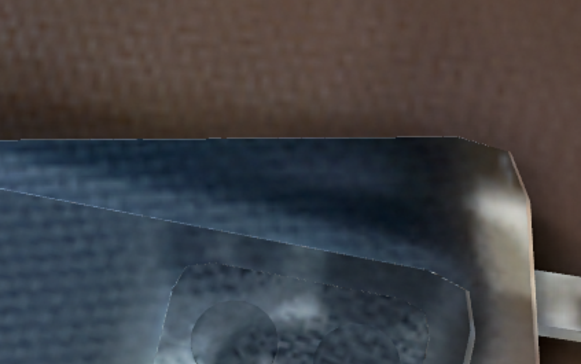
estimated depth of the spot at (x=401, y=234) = 60.5 cm
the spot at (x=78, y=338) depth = 58.8 cm
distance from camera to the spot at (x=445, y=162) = 60.9 cm
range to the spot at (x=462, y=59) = 63.6 cm
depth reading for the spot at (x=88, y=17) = 63.7 cm
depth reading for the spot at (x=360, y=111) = 63.2 cm
